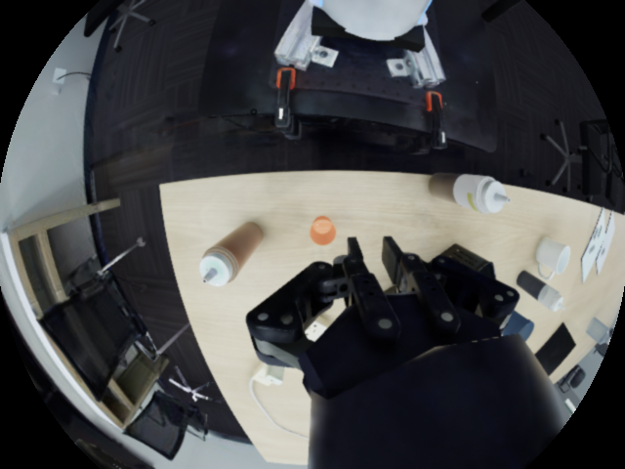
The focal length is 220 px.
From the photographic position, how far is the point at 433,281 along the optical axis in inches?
3.46

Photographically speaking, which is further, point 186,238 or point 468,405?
point 186,238

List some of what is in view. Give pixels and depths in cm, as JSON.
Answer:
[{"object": "sauce bottle", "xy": [243, 242], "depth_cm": 28.6}, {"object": "chair", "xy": [107, 323], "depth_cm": 67.7}, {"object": "white mug", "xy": [552, 249], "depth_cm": 31.0}, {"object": "orange cup", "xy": [319, 236], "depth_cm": 36.0}, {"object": "white capped bottle", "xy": [542, 291], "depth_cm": 29.5}]

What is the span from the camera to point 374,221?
1.198ft

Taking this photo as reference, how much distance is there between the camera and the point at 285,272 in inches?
15.60

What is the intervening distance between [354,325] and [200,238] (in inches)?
15.09

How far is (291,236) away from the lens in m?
0.377

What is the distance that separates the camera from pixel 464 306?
99 mm

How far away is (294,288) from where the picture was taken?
100mm

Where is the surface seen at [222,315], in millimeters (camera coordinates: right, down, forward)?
(-200, 178, 432)

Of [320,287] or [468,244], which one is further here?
[468,244]

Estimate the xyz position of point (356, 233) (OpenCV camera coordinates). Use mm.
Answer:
(77, -3, 372)

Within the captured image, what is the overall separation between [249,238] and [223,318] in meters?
0.244

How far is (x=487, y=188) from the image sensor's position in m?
0.194

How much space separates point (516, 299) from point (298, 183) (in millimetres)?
328

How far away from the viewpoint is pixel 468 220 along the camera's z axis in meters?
0.358

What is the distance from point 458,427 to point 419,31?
1.331ft
